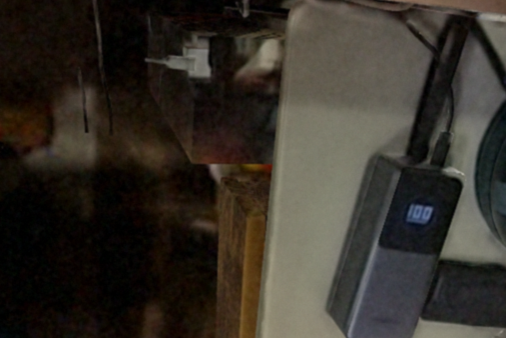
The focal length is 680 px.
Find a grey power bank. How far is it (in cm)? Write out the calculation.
Location: (413, 186)
Endpoints: (373, 172), (458, 200)
Size in pixels = sqrt((458 - 373)**2 + (200 - 172)**2) = 89 px
Real size ~ 6.2 cm
Distance from the camera = focal length * real size / size in pixels = 680 * 6.2 / 89 = 47.4 cm
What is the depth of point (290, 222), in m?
0.491
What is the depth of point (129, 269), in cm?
127.6
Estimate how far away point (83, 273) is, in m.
1.260
